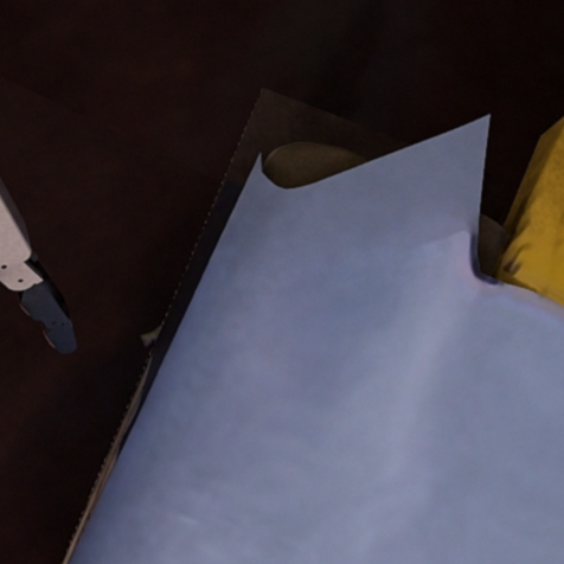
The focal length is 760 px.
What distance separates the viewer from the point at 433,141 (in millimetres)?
999

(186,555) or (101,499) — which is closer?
(186,555)

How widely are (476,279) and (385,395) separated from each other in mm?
193

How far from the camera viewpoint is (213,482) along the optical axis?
0.85m

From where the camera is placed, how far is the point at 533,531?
895 mm

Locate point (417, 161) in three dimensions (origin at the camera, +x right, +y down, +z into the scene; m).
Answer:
(0.176, -0.157, 0.989)

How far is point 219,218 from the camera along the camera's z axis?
1107 mm

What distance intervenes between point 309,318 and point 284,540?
0.25 meters

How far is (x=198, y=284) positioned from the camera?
3.366 feet

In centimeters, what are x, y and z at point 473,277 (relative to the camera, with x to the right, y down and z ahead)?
(23.9, -0.5, 95.7)

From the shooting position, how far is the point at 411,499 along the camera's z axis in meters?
0.88

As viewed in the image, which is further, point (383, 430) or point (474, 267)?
point (474, 267)

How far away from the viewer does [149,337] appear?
109.7 cm

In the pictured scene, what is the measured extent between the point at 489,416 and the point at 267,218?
1.193ft

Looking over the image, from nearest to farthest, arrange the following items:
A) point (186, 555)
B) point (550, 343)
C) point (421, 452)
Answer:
1. point (186, 555)
2. point (421, 452)
3. point (550, 343)

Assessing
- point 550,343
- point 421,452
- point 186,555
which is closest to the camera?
point 186,555

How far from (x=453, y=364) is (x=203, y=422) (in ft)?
1.01

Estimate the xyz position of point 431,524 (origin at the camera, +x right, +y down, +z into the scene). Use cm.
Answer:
(17.0, 27.5, 88.0)

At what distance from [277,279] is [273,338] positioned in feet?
0.24

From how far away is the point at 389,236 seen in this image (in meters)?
0.95

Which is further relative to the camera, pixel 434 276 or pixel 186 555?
pixel 434 276

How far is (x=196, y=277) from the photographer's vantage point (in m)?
1.08

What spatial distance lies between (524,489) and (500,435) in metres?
0.07
